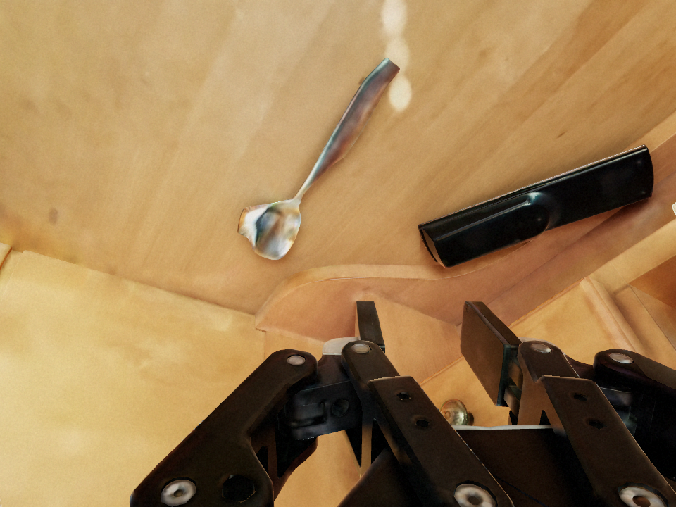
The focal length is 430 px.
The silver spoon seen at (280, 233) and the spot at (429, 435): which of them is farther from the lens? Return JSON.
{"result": "silver spoon seen at (280, 233)"}

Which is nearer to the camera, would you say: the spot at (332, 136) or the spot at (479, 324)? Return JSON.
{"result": "spot at (479, 324)"}

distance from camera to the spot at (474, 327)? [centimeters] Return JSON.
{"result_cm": 15.3}

